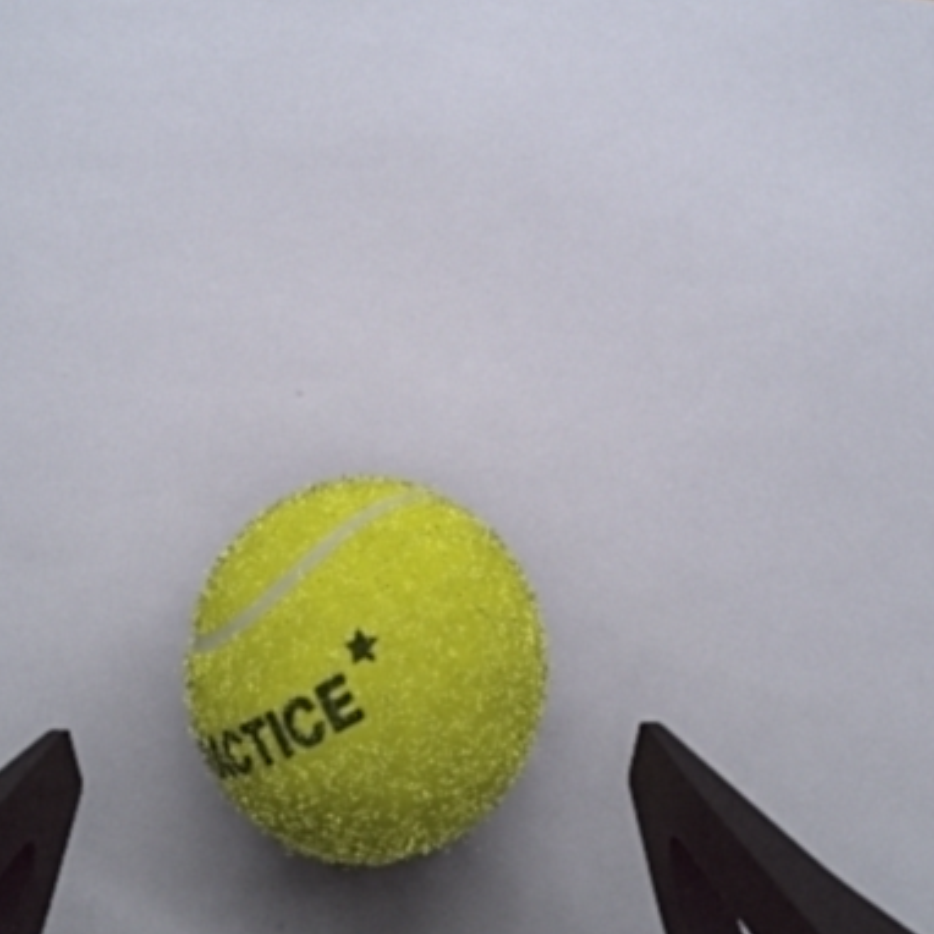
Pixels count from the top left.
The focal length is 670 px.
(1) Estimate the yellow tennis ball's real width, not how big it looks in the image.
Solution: Best guess: 5.9 centimeters.
